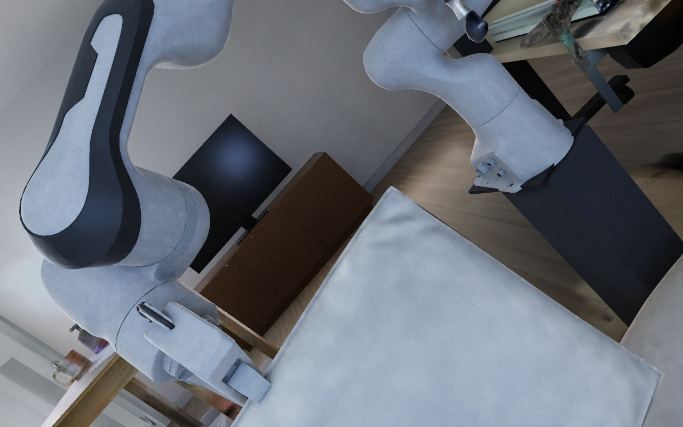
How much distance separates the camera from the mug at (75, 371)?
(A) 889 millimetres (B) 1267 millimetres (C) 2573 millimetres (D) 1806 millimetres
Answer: B
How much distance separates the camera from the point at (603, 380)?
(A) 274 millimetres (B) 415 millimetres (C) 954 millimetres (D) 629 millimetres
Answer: B
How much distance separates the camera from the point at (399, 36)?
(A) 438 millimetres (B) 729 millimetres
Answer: B
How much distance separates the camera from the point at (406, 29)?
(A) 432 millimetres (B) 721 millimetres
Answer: B
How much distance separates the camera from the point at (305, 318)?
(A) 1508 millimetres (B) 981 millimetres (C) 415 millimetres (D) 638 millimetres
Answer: C
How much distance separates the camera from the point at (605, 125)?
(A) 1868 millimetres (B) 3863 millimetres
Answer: A
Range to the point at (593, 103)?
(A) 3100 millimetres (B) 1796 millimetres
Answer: B
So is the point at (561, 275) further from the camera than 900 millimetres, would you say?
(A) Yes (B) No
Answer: A
